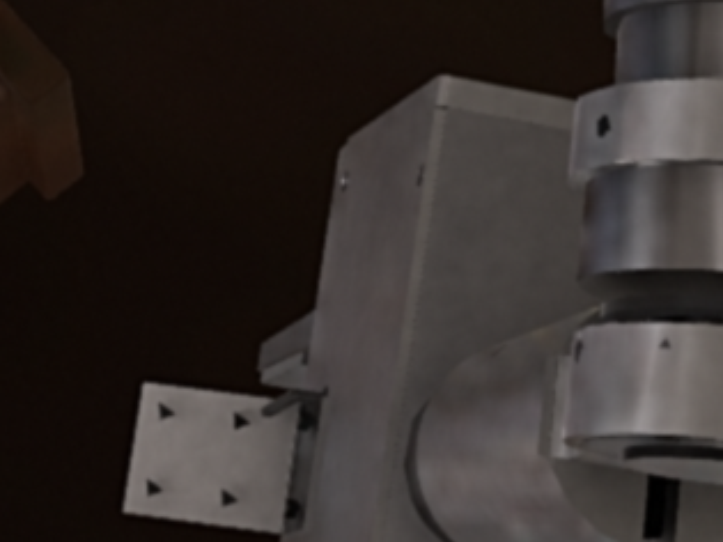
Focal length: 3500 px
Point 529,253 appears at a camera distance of 26in.
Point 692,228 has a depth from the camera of 20in.
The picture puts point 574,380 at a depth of 20in.
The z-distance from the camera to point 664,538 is 22in.
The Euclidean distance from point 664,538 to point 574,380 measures 2in.
